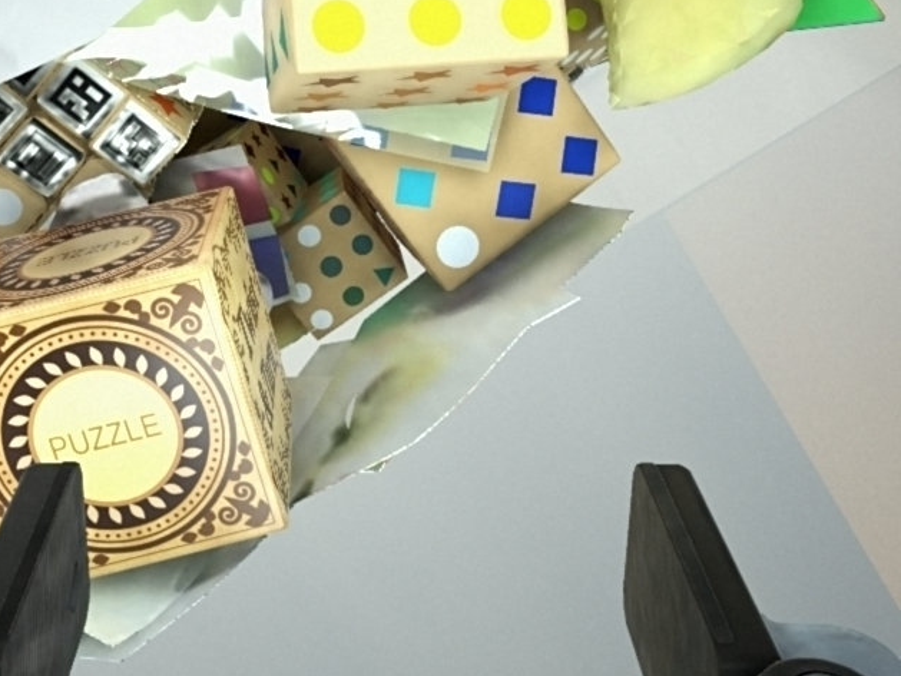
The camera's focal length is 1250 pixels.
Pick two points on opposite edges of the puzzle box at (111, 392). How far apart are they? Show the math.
Physical span: about 8.5 cm
Endpoints: (63, 197), (154, 562)
Span in pixels = sqrt((154 - 63)^2 + (562 - 197)^2) = 376 px
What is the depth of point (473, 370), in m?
0.280
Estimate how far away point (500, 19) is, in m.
0.249
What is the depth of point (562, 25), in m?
0.252
